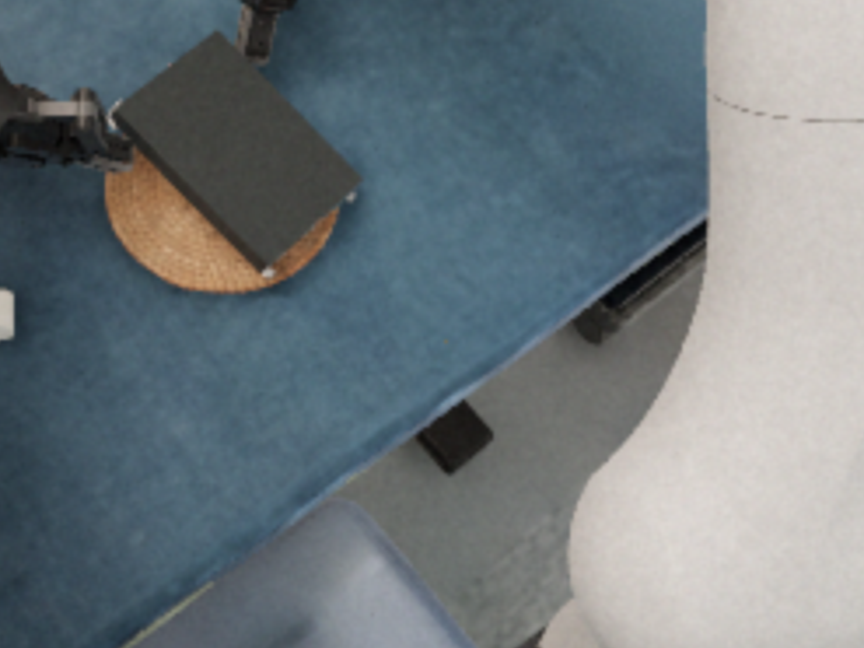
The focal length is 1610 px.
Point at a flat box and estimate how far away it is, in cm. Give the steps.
Pixel: (253, 194)
Edges: (159, 73), (312, 227)
Size in pixels = √((312 - 159)² + (227 - 73)²) = 217 px
True size ≈ 14.4 cm
Depth = focal length × true size / size in pixels = 1610 × 14.4 / 217 = 106.8 cm
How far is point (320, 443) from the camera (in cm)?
102.9
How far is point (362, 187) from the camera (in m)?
1.128
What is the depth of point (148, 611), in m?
0.956
